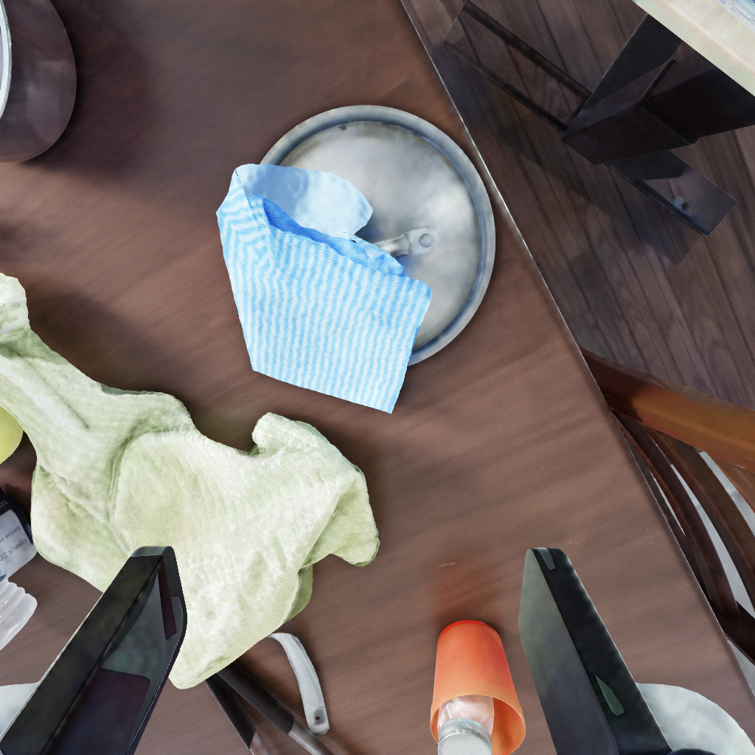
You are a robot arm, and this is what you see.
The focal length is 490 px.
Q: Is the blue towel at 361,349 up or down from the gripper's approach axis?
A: down
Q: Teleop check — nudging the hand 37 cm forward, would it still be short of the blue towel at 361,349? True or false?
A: false
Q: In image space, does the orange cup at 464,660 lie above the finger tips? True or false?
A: false
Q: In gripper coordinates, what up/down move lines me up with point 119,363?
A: 6.0 cm down
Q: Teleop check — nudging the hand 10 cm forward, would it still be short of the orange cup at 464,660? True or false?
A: true
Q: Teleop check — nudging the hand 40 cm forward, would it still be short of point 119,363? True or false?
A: false
